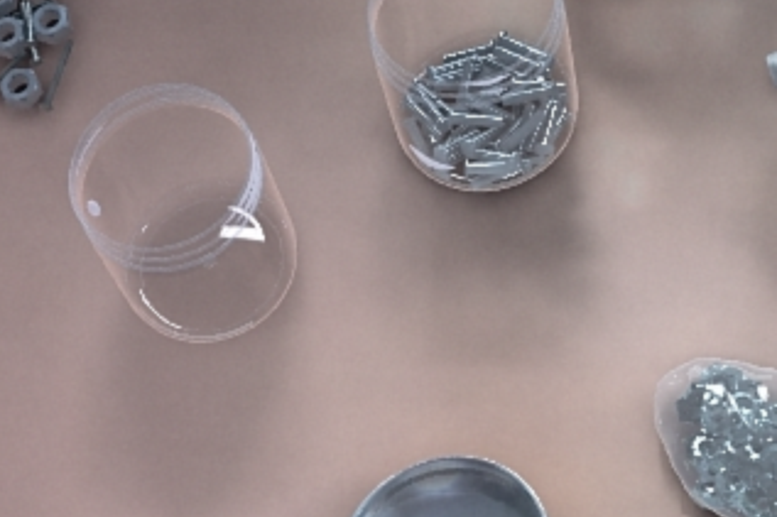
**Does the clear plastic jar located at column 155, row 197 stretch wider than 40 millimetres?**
yes

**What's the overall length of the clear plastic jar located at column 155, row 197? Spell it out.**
one hundred seventeen millimetres

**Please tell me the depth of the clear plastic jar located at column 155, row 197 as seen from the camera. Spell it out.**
one thousand seventeen millimetres

